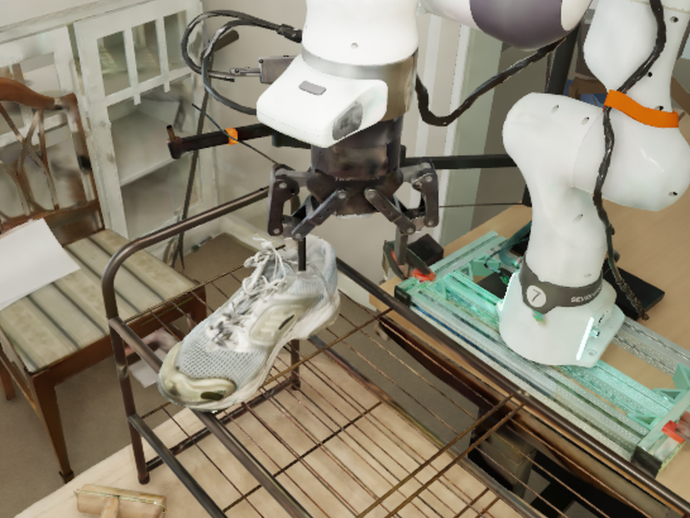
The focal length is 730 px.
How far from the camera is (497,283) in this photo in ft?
4.311

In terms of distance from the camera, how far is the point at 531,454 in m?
1.258

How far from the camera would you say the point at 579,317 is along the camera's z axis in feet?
3.565

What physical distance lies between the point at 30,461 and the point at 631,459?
5.372 feet

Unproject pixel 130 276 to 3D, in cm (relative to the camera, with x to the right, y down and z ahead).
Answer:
(-57.7, 4.6, 196.2)

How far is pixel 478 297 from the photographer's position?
127.2cm

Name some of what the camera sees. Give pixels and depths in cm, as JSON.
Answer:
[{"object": "wooden roller", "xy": [134, 509], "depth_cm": 99.5}, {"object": "shoe rack", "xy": [672, 500], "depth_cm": 71.1}, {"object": "wooden chair", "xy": [52, 343], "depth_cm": 174.2}]

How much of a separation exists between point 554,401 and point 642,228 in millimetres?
590

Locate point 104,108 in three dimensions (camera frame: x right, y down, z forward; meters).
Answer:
(-0.745, -0.467, 2.250)

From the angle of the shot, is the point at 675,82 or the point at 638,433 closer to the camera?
the point at 638,433

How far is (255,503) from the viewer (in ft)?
3.448

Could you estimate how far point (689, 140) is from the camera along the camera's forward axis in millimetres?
1855

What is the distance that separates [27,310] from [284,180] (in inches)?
56.98

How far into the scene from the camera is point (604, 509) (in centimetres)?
169.5

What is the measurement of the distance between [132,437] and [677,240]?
112.8 cm

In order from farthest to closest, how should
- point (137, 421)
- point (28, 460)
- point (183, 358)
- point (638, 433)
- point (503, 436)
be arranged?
point (28, 460)
point (503, 436)
point (638, 433)
point (137, 421)
point (183, 358)

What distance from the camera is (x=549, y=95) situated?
99.9 centimetres

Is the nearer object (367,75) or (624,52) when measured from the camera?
(367,75)
